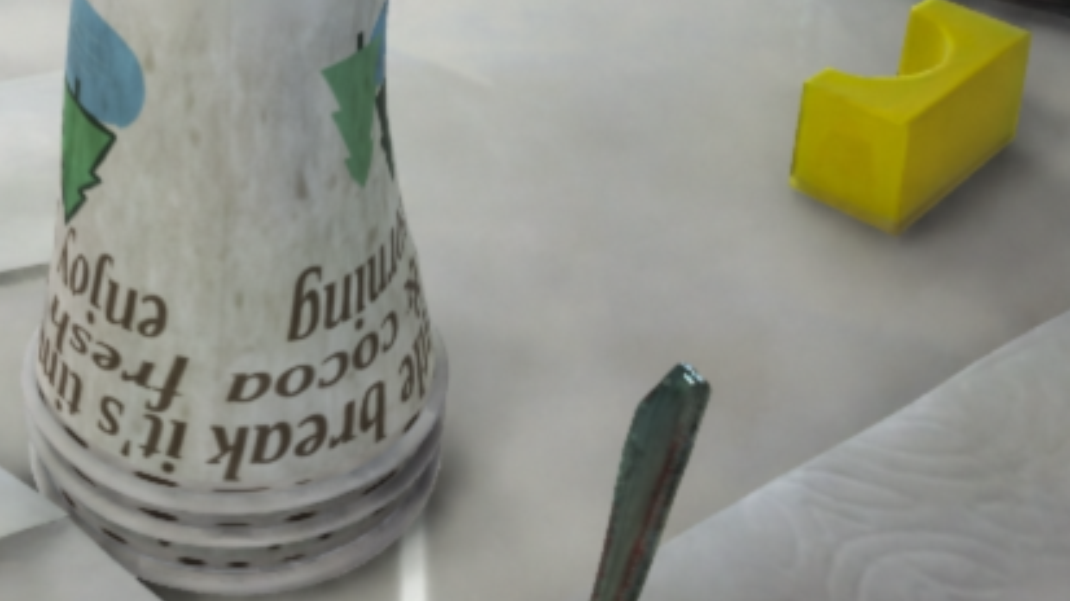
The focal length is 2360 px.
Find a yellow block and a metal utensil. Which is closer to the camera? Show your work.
Yellow block: pixel (902, 143), depth ~ 56.8 cm
Metal utensil: pixel (664, 408), depth ~ 37.7 cm
Compare the depths: 37.7 < 56.8
Closer to the camera: metal utensil
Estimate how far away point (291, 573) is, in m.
0.473
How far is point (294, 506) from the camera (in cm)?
46.3
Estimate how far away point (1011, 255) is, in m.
0.573
